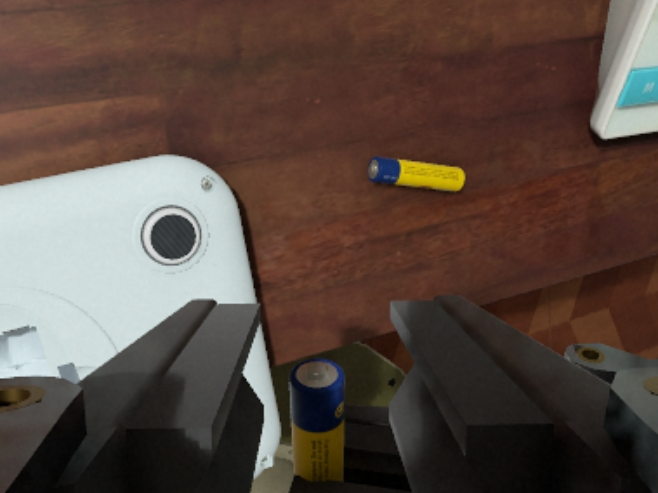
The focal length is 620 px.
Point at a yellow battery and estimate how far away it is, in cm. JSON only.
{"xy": [327, 414], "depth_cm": 11.3}
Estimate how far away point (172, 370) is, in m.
0.07
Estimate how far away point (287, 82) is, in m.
0.23
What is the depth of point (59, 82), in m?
0.20
